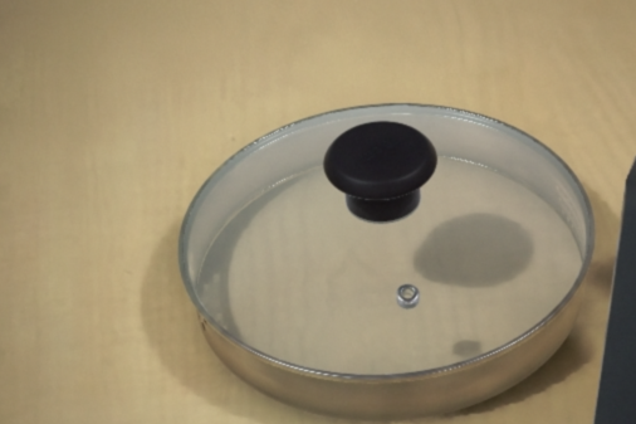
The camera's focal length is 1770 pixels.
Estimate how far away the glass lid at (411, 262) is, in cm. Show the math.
Physical size ≈ 20.0 cm
Edge pixels: (178, 262), (590, 262)
Size in pixels = 590 − 178 = 412 px
Distance = focal length × physical size ÷ size in pixels = 1770 × 20.0 ÷ 412 = 85.9 cm
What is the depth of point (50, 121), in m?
1.01
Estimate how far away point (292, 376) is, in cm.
81.9
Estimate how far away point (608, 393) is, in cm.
40.4
